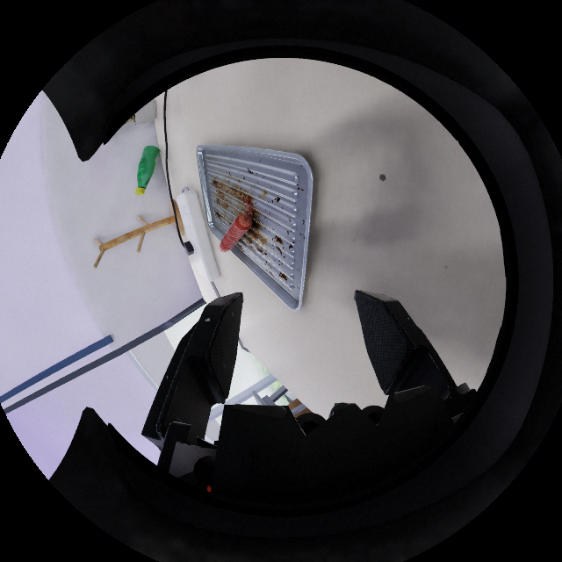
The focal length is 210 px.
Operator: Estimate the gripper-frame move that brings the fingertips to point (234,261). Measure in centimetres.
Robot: 7.8 cm to the left; 6.4 cm down; 18.7 cm forward
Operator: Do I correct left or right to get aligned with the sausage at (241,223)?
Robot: left
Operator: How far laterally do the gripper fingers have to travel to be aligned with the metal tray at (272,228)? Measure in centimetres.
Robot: 1.7 cm to the left
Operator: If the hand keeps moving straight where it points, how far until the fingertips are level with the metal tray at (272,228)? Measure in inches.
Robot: approximately 3.3 in
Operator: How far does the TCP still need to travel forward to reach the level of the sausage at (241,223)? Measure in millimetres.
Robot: approximately 100 mm
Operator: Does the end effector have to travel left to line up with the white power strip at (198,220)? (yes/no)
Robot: yes
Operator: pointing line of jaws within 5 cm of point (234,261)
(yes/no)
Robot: no
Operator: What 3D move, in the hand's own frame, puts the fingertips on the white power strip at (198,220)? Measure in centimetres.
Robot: 15.2 cm to the left; 1.5 cm down; 25.1 cm forward
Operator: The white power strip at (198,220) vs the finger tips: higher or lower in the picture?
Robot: higher
